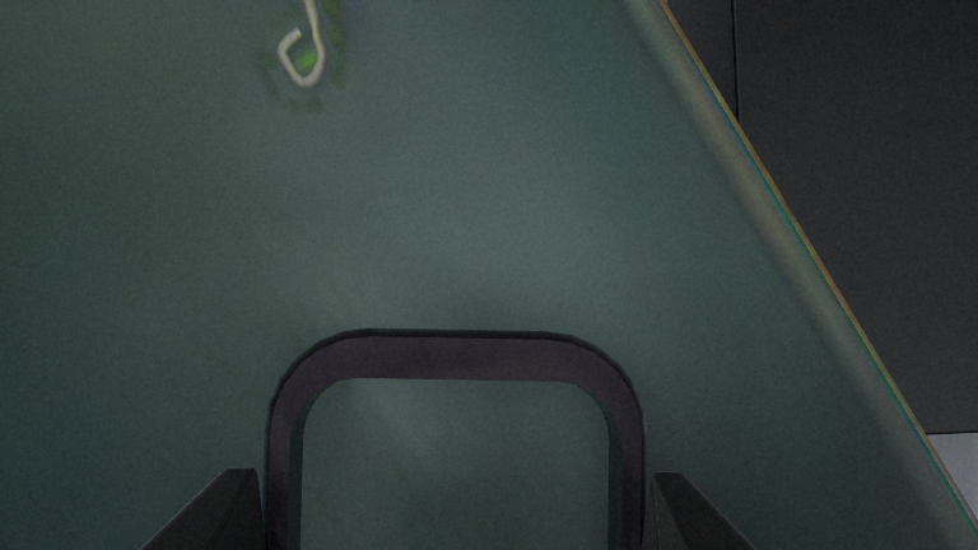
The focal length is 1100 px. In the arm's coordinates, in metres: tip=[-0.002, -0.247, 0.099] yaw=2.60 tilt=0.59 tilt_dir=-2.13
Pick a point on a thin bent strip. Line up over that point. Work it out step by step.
Thin bent strip: at (285, 47)
Where the gripper would land: (453, 478)
Error right in the image ≈ -0.022 m
Error up in the image ≈ 0.052 m
Image right, in the arm's axes = (cos(yaw), sin(yaw)) = (cos(2.60), sin(2.60)) = (-0.857, 0.516)
Image up, in the arm's axes = (-sin(yaw), cos(yaw)) = (-0.516, -0.857)
Move = error right × image right + error up × image up = -0.022 × (-0.857, 0.516) + 0.052 × (-0.516, -0.857) = (-0.008, -0.056) m
Target = tip + move = (-0.002, -0.247) + (-0.008, -0.056) = (-0.010, -0.303) m
Distance to move = √((-0.008)² + (-0.056)²) = 0.057 m
Already lined up (within 0.02 m)? 0.057 ≥ 0.02, so no
